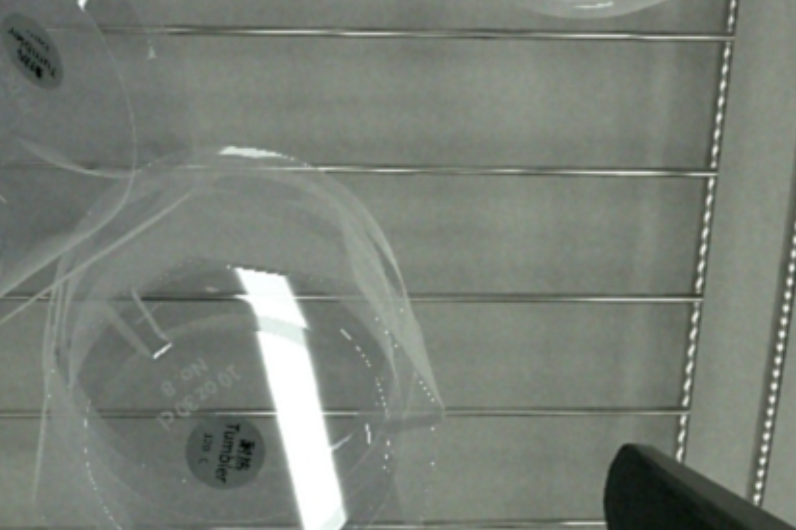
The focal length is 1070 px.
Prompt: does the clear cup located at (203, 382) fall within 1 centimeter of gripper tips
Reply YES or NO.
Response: NO.

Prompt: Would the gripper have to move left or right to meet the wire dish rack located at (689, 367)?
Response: Right.

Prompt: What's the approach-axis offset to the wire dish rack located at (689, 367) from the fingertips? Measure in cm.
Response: 8.4 centimeters.

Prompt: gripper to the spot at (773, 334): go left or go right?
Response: Right.

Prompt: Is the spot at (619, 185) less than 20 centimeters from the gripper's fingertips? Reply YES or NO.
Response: YES.

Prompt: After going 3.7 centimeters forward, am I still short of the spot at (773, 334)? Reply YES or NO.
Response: YES.

